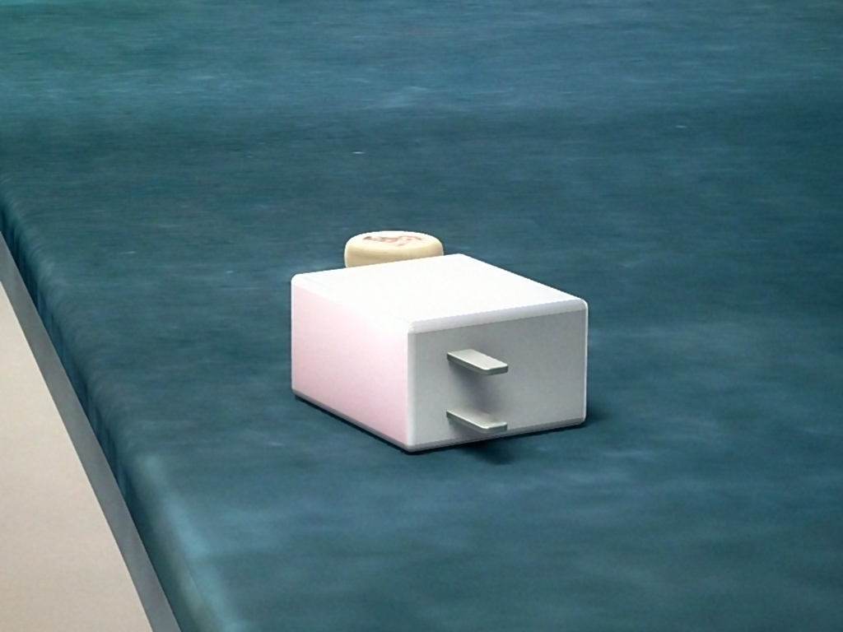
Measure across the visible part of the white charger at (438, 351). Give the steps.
Actual span ≈ 7.0 cm
Edges: (291, 371), (586, 333)
Span in pixels = √((586 - 291)² + (371 - 333)²) = 297 px
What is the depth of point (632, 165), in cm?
91.9
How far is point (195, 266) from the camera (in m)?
0.779
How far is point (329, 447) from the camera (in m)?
0.617
